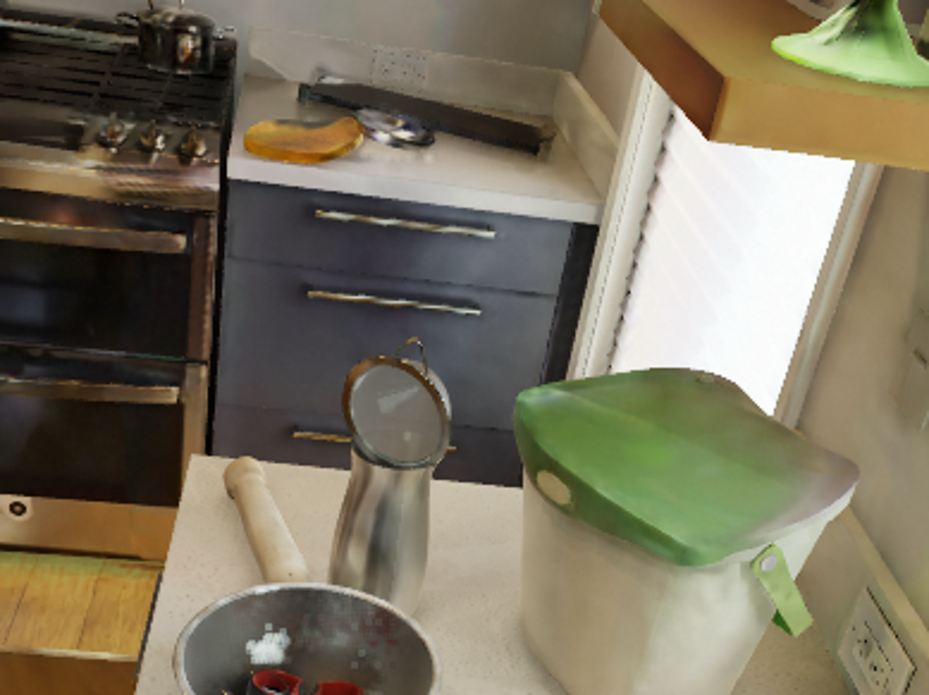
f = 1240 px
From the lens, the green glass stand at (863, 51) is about 2.5 feet away.
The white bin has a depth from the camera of 2.9 feet.
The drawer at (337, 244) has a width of 0.5 feet.
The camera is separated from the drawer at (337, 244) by 7.7 feet.
